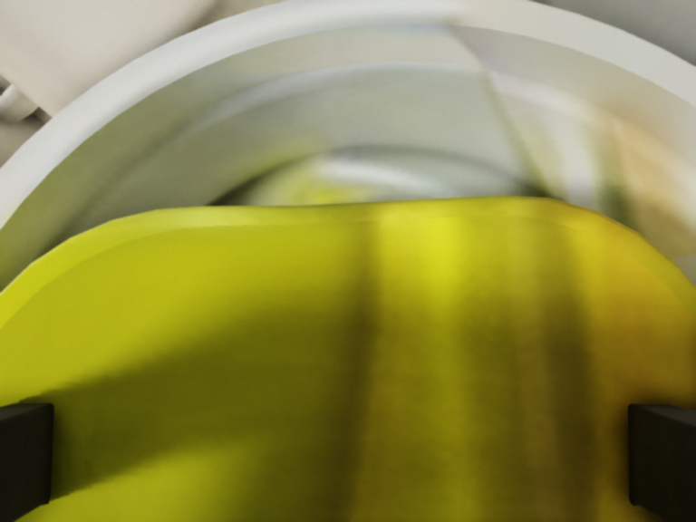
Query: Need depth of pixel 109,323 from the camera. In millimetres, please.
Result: 65
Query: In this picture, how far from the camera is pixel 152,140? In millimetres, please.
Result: 83
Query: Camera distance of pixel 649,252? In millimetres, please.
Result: 64
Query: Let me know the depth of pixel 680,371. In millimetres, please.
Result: 63
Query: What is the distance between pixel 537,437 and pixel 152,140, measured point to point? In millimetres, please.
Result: 61
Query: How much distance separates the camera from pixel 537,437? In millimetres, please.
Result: 65
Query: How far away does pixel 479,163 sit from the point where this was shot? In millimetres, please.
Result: 109
